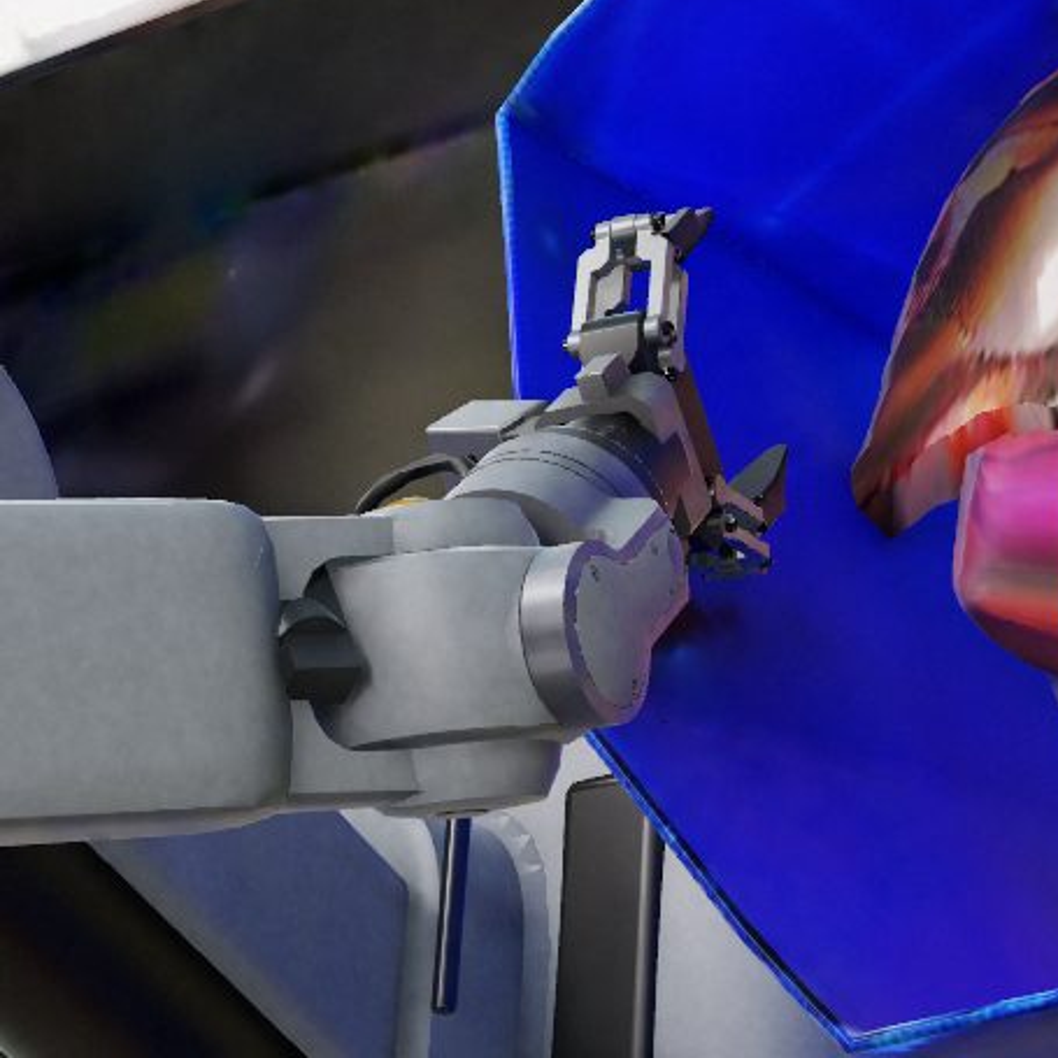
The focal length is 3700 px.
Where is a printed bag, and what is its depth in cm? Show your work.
Pixel: (1049, 545)
Opposite edges: (1032, 667), (1048, 430)
Span in the image = sqrt((1048 - 1032)^2 + (667 - 430)^2) = 238 px
Physical span ≈ 10.4 cm
Distance = focal length * physical span / span in the image = 3700 * 10.4 / 238 = 161.7 cm
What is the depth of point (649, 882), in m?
1.790
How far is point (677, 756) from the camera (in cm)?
145.7
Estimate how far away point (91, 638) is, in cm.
106.9
